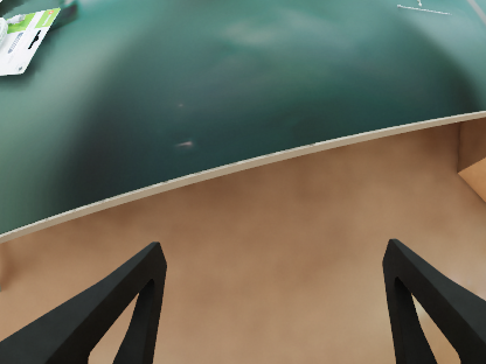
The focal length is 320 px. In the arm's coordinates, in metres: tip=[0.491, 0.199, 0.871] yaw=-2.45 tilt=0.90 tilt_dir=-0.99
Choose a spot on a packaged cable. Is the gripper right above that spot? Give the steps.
Packaged cable: pixel (0, 58)
Going straight down, the gripper lands at: (237, 279)
Error right in the image ≈ -0.313 m
Error up in the image ≈ 0.216 m
Image right, in the arm's axes = (cos(yaw), sin(yaw)) = (cos(-2.45), sin(-2.45)) = (-0.770, -0.638)
Image up, in the arm's axes = (-sin(yaw), cos(yaw)) = (0.638, -0.770)
Move = error right × image right + error up × image up = -0.313 × (-0.770, -0.638) + 0.216 × (0.638, -0.770) = (0.379, 0.033) m
Goal = tip + move = (0.491, 0.199) + (0.379, 0.033) = (0.870, 0.232) m
Length of the move = √(0.379² + 0.033²) = 0.380 m
Lined up (within 0.02 m)? 0.380 ≥ 0.02, so no
